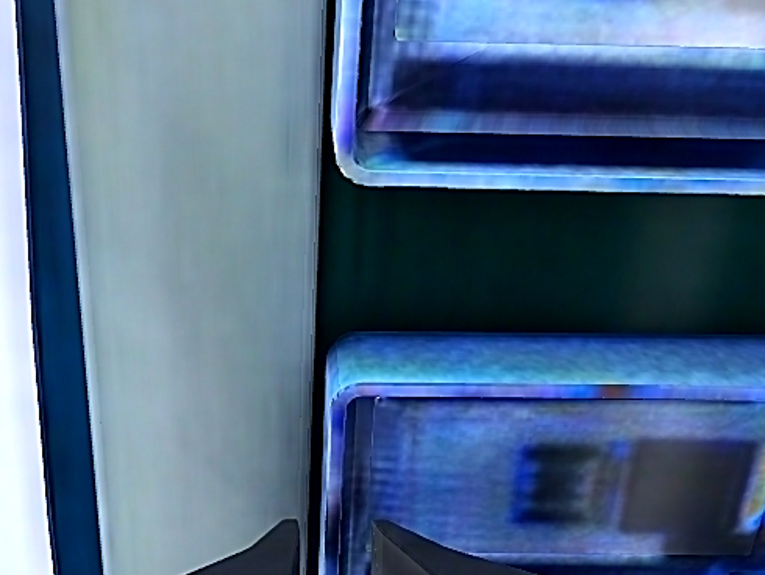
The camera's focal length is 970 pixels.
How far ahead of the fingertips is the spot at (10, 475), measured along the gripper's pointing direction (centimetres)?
1.2
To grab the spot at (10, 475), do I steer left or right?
left
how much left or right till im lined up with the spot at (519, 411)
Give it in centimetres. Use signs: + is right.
+3.5
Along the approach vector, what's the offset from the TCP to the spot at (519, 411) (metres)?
0.011
